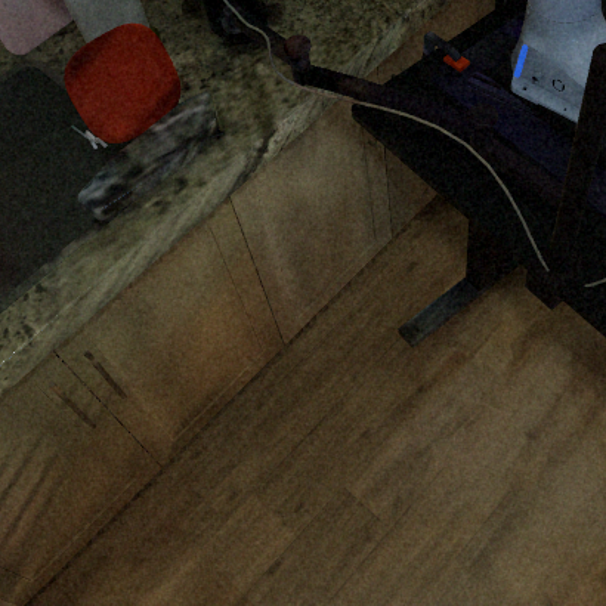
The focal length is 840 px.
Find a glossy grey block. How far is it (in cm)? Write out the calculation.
Location: (181, 124)
Edge pixels: (86, 211), (215, 108)
Apparent span = sqrt((215 - 86)^2 + (211 - 108)^2) = 165 px
Physical span: about 28.5 cm
Distance = focal length * physical span / apparent span = 840 * 28.5 / 165 = 145.1 cm
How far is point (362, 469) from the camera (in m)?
2.013
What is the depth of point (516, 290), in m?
2.230
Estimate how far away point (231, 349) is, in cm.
188.9
